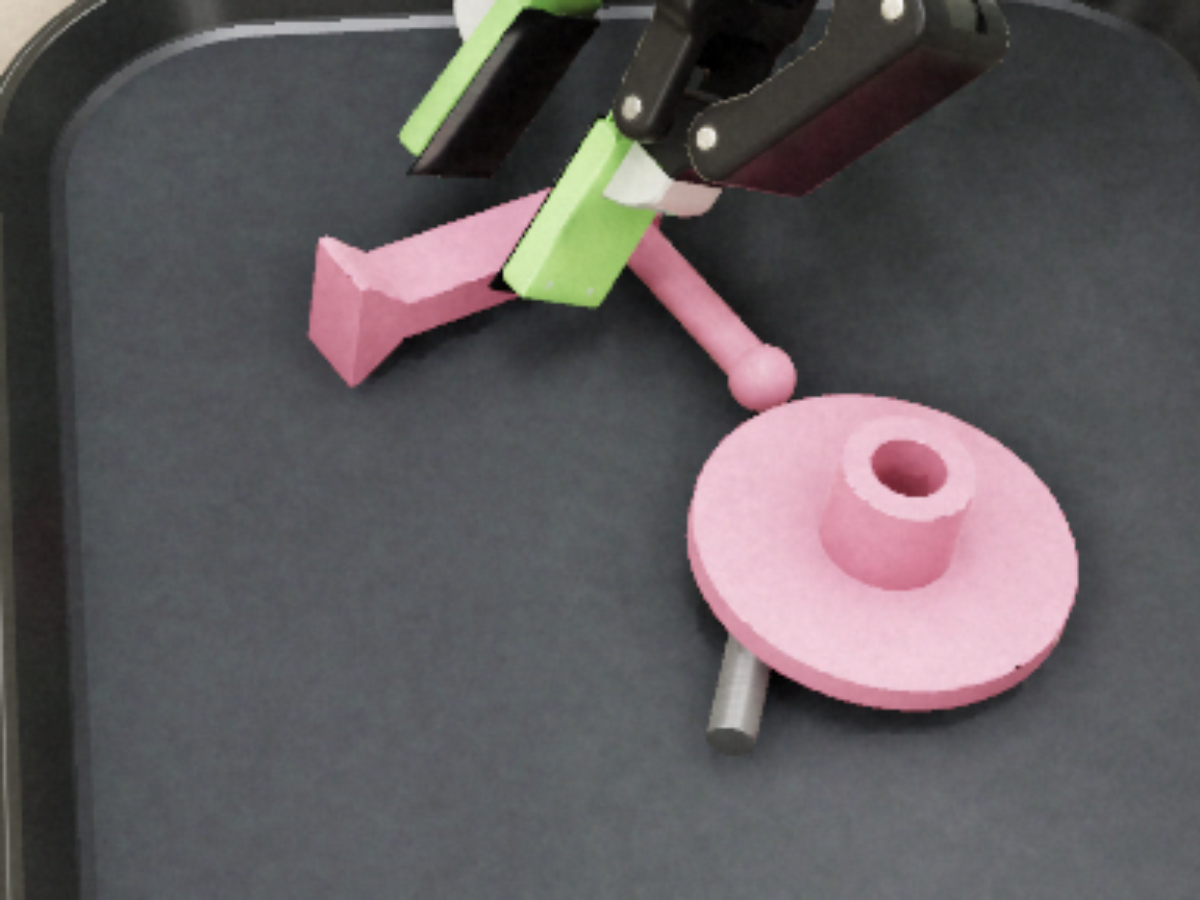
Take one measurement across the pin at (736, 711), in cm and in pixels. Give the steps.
Actual span ≈ 2.0 cm
Edges: (727, 755), (749, 651)
Apparent span = √((749 − 727)² + (755 − 651)²) = 106 px
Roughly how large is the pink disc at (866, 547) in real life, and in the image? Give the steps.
Actual span ≈ 7.3 cm
Edges: (695, 490), (1068, 614)
Apparent span = √((1068 − 695)² + (614 − 490)²) = 393 px
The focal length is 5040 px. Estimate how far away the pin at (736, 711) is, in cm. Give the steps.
Depth = focal length × actual span ÷ apparent span = 5040 × 2.0 ÷ 106 = 95.1 cm
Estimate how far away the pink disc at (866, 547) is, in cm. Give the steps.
Depth = focal length × actual span ÷ apparent span = 5040 × 7.3 ÷ 393 = 93.6 cm
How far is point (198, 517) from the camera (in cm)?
95.4
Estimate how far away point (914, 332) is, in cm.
99.6
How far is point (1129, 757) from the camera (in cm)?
93.0
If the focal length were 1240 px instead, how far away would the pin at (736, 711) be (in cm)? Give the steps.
Depth = focal length × actual span ÷ apparent span = 1240 × 2.0 ÷ 106 = 23.4 cm
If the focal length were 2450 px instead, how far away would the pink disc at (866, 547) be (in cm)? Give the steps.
Depth = focal length × actual span ÷ apparent span = 2450 × 7.3 ÷ 393 = 45.5 cm
